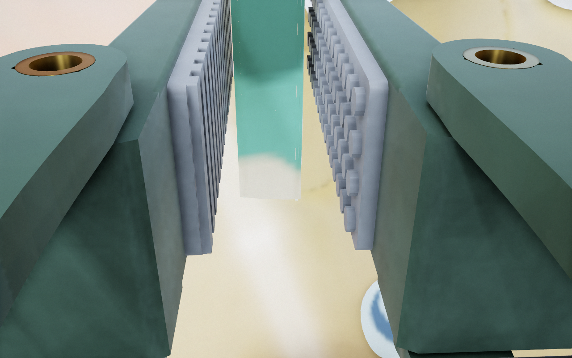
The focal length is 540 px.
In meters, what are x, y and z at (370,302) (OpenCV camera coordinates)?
(0.042, 0.061, 0.268)

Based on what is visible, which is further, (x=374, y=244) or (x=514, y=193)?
(x=374, y=244)

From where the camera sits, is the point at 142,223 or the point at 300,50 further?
the point at 300,50

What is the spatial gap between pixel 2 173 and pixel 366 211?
4.3 cm

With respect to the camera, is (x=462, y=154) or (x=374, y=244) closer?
(x=462, y=154)

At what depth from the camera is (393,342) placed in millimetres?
61

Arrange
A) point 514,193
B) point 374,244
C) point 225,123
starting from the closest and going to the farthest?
point 514,193, point 374,244, point 225,123

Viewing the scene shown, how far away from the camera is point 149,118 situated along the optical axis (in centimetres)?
4.6

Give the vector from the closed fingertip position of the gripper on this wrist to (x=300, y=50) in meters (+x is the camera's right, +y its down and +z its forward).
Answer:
(0.006, 0.010, -0.021)

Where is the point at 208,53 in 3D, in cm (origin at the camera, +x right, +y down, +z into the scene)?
(-1.0, -1.5, 6.7)

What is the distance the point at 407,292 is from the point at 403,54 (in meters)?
0.03

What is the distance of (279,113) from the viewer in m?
0.10

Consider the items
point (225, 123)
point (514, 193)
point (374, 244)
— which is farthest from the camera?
point (225, 123)

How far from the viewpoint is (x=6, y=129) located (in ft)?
0.11

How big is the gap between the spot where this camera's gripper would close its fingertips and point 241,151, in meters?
0.03

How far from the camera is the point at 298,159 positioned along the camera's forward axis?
0.11 metres

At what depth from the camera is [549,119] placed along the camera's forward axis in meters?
0.03

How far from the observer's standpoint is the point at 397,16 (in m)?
0.07

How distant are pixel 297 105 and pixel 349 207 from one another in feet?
0.13

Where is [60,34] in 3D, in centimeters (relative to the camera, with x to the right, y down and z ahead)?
(-8.6, -5.5, 20.8)

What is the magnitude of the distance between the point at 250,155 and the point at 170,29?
40 mm

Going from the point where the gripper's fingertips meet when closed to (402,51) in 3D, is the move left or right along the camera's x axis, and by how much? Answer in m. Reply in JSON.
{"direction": "right", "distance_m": 0.017}

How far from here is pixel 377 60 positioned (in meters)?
0.06

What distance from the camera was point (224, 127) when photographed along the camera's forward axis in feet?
0.30
